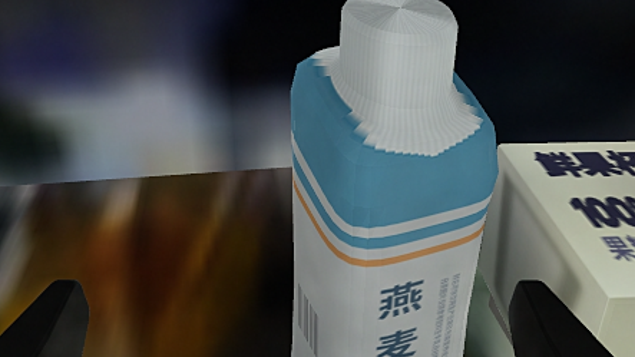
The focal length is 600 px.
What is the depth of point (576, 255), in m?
0.146
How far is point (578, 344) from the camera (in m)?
0.092
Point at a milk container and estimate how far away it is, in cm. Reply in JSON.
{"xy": [376, 145], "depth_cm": 15.2}
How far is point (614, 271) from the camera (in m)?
0.139
